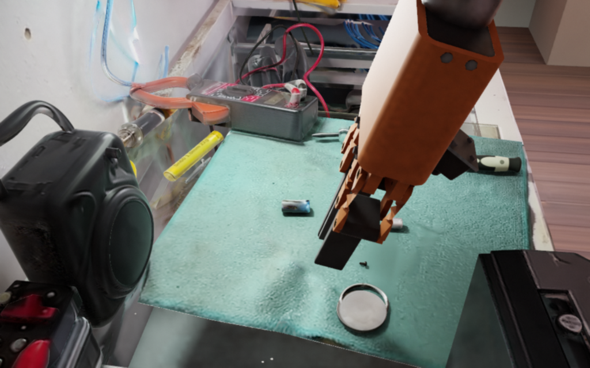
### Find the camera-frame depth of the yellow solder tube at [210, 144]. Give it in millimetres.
approx. 586 mm

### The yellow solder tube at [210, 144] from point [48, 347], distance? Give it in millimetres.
approx. 303 mm

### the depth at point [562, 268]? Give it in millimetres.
approx. 231 mm

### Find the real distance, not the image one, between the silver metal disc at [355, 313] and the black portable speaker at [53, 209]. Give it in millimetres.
approx. 231 mm

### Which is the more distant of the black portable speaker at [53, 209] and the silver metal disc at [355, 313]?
the silver metal disc

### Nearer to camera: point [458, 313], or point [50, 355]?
point [50, 355]

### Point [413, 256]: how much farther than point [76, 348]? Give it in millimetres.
approx. 114 mm

